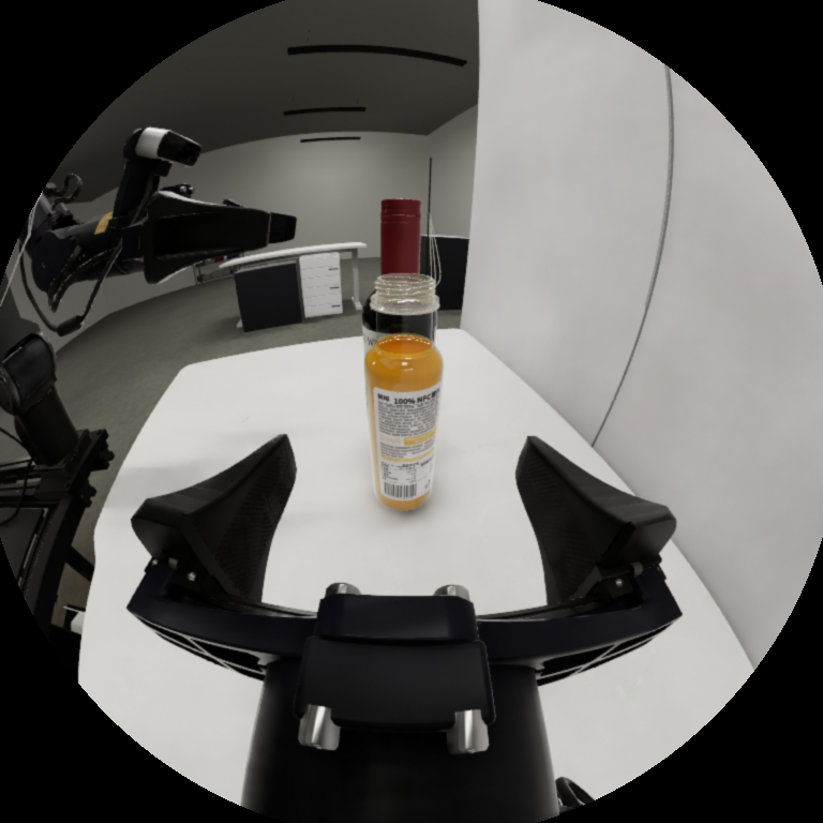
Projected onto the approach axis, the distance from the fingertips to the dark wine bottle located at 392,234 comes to 11.7 centimetres.
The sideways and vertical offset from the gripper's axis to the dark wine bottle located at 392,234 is 1.0 centimetres left and 10.2 centimetres up.
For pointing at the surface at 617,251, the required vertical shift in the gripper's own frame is up.
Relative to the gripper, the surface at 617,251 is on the right.
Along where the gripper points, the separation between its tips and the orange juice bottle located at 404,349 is 6.5 centimetres.
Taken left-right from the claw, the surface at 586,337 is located 21.1 centimetres right.
